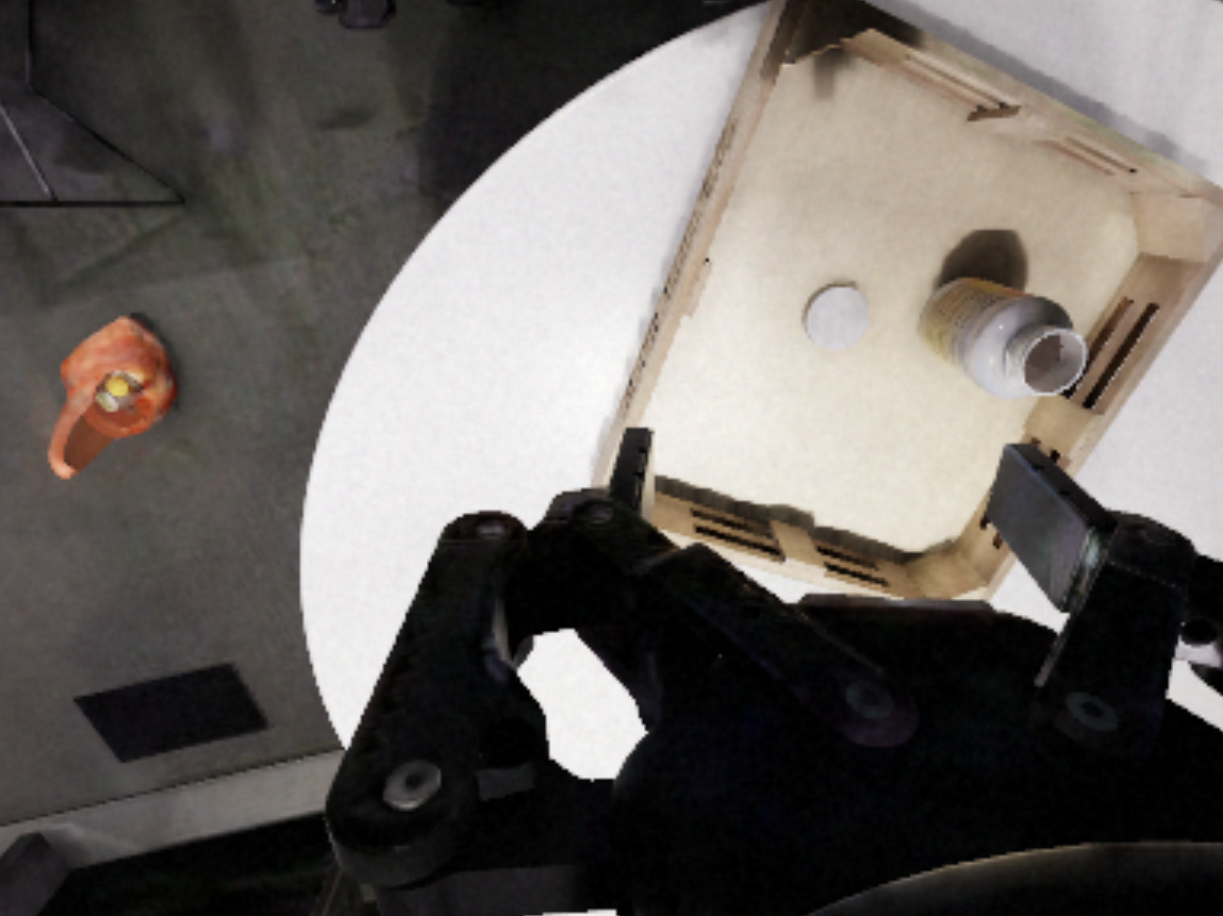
Determine the length of the white bottle at <981, 330>.
[A] 18.0 centimeters [B] 34.3 centimeters [C] 9.5 centimeters
Answer:
C
Check whether the width of the white bottle at <981, 330> is under 8 centimeters.
[A] Yes [B] No
Answer:
A
What distance separates the orange bag at <151, 368> from the camera?
[A] 84.4 centimeters [B] 34.8 centimeters [C] 54.2 centimeters [D] 131.3 centimeters
Answer:
D
How far does the camera sit from the white bottle at <981, 330>?
[A] 21.3 centimeters [B] 33.1 centimeters [C] 51.3 centimeters [D] 13.7 centimeters
Answer:
B
